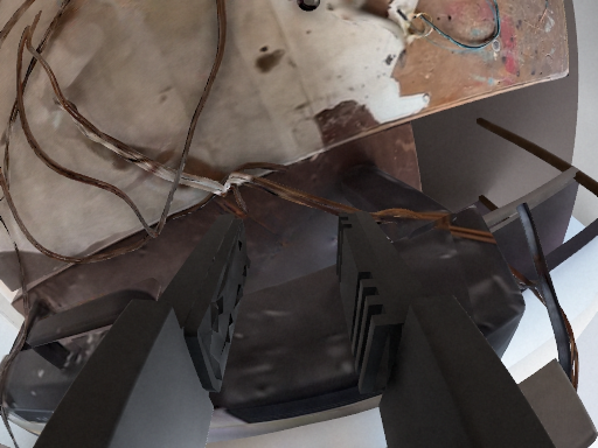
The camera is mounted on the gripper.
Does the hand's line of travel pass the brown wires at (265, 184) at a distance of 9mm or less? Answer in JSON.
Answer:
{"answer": false}
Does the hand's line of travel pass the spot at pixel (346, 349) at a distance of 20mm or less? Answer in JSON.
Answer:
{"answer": false}
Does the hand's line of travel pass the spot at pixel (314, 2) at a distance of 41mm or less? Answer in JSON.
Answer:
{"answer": false}
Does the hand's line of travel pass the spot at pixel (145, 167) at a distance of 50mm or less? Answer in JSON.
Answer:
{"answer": false}
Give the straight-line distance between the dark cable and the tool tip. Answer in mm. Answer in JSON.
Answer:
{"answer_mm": 128}
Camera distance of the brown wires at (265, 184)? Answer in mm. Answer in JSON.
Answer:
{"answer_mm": 157}
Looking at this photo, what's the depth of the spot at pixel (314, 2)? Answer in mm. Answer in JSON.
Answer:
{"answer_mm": 132}
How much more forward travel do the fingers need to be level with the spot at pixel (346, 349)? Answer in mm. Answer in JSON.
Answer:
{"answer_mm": 11}
